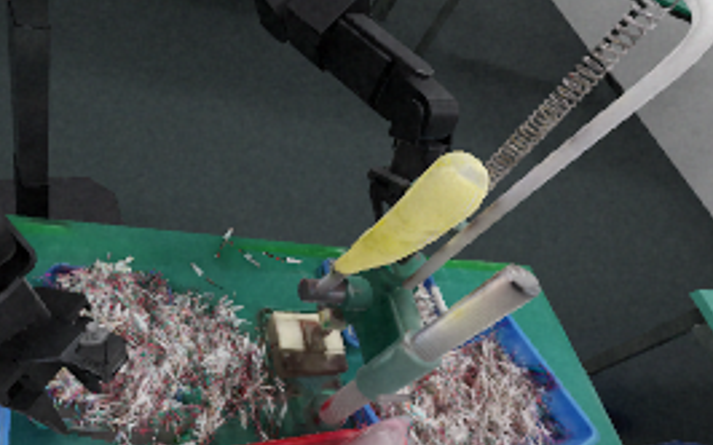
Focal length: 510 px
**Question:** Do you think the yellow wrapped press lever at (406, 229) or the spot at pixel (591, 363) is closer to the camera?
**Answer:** the yellow wrapped press lever at (406, 229)

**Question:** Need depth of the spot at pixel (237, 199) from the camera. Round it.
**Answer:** 76 inches

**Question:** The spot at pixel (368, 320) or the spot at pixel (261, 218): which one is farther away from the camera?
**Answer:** the spot at pixel (261, 218)

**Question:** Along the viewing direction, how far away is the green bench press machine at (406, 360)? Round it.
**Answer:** 19 inches

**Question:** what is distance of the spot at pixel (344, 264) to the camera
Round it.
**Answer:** 19 inches

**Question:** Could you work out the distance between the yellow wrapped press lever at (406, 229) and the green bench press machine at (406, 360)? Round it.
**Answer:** 6 inches

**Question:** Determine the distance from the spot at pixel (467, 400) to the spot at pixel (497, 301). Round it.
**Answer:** 16 inches

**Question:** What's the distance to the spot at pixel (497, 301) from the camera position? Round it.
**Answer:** 17 inches

